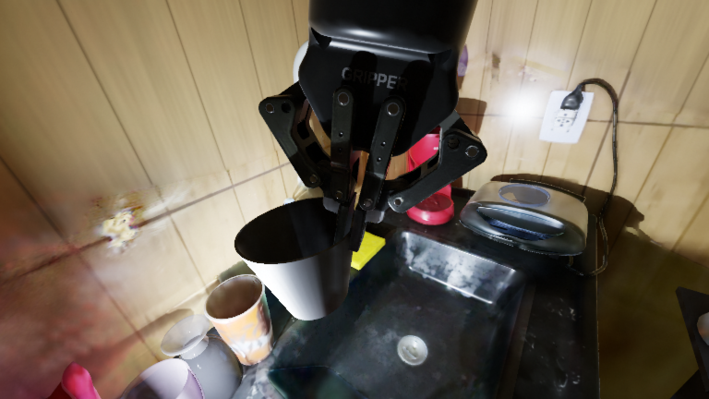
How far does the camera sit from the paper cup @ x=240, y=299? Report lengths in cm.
42.6
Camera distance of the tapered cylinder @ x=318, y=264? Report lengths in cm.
16.5
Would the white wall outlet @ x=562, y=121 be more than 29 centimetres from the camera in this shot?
Yep.
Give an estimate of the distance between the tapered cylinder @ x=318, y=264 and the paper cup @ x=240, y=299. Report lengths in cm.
33.4
